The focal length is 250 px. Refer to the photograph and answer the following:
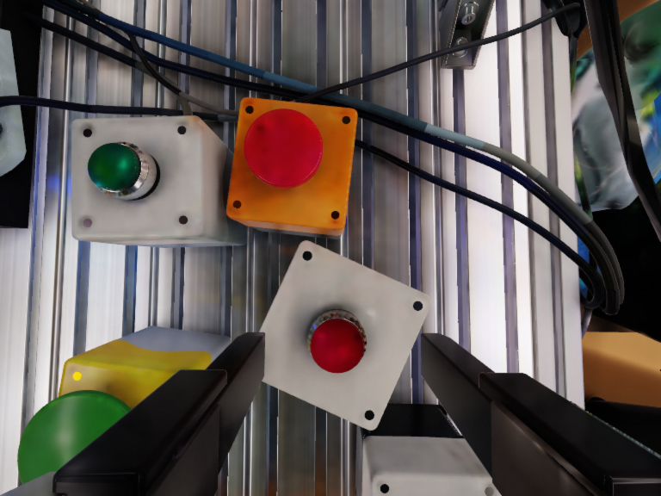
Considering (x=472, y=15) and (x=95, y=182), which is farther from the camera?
(x=472, y=15)

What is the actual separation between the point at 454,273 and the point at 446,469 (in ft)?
0.428

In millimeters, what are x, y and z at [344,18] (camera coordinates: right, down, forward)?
(13, -205, 220)

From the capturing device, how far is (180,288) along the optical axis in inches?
8.49

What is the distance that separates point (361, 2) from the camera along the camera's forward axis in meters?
0.228

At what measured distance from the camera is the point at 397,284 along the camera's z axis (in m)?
0.124

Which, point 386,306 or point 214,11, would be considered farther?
point 214,11

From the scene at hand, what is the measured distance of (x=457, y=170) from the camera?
0.221m

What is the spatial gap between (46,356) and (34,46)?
26.3 centimetres

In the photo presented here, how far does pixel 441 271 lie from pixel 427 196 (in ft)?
0.213

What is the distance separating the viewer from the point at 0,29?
0.189 metres

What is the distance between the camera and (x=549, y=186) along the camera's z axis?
0.180 m

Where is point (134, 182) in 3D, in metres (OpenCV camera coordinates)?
(-0.099, -0.033, 0.124)

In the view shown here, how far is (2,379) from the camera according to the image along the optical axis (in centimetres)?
20.2

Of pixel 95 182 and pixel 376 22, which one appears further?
pixel 376 22

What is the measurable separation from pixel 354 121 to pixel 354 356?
12.7 cm

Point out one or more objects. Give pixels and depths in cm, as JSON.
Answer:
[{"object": "white box", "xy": [342, 313], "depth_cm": 11.3}, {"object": "orange box", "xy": [284, 182], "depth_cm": 12.1}]

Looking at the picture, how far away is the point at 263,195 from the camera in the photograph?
143 millimetres
